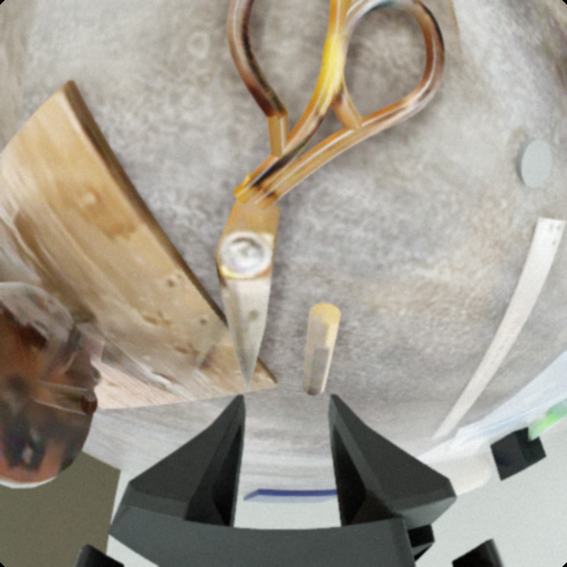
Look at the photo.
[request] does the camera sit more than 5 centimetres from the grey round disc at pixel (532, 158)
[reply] Yes
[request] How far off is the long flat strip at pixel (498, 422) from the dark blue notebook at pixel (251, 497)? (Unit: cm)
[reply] 52.3 centimetres
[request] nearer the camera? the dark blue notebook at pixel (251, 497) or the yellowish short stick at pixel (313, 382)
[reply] The yellowish short stick
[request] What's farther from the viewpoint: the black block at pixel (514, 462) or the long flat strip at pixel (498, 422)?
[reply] The black block
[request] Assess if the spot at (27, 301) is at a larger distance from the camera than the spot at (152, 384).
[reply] No
